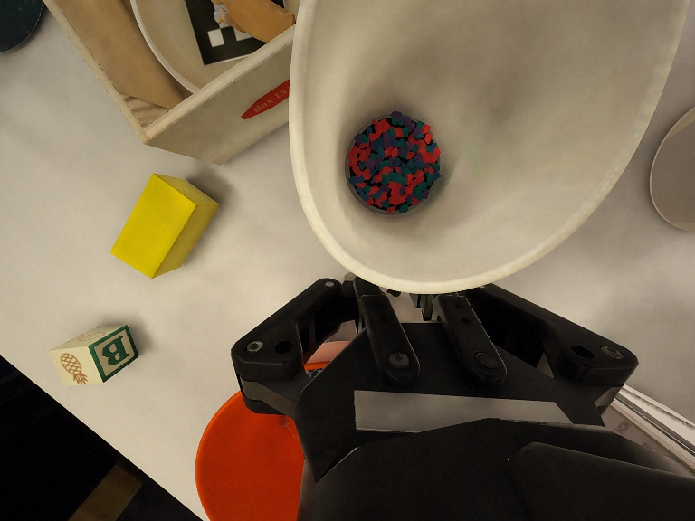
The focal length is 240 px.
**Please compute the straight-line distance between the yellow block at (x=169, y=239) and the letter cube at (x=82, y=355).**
10.9 cm

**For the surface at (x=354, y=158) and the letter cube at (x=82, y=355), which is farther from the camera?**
the letter cube at (x=82, y=355)

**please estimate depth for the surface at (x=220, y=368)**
20.0 cm

